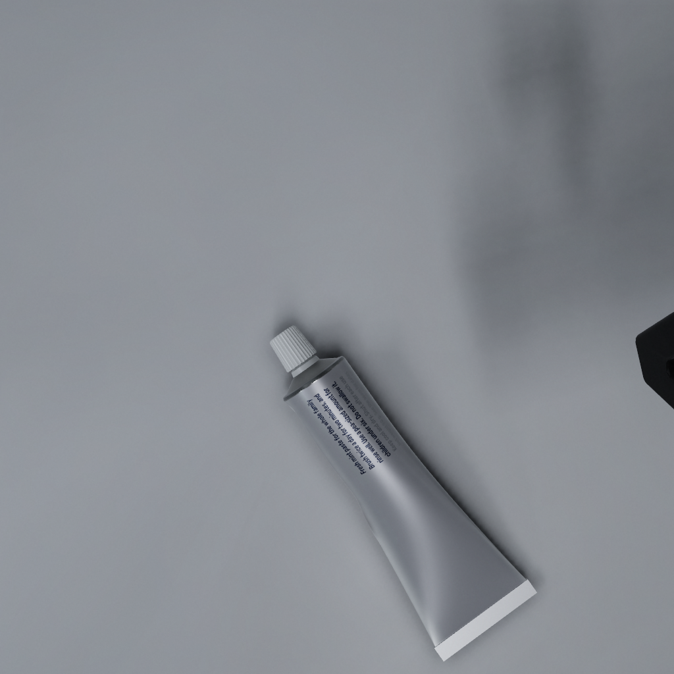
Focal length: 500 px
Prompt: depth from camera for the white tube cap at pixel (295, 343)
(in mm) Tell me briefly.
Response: That's 220 mm.

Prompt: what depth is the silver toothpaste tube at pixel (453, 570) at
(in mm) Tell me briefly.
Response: I'd estimate 223 mm.

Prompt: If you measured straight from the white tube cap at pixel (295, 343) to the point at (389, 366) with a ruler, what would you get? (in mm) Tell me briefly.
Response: Estimated: 52 mm.

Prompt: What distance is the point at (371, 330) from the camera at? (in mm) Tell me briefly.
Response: Close to 247 mm.

